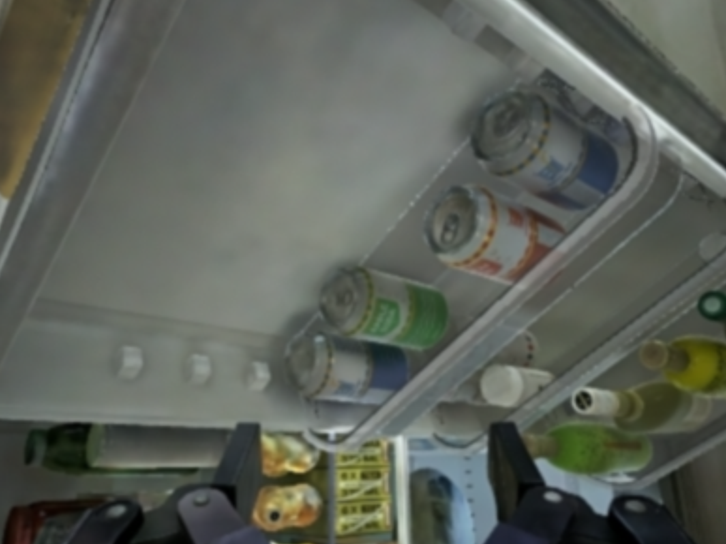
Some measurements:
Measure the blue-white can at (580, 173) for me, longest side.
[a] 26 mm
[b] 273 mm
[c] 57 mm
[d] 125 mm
[d] 125 mm

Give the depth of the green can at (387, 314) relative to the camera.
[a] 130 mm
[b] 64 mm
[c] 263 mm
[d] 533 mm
[d] 533 mm

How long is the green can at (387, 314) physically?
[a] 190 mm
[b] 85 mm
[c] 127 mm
[c] 127 mm

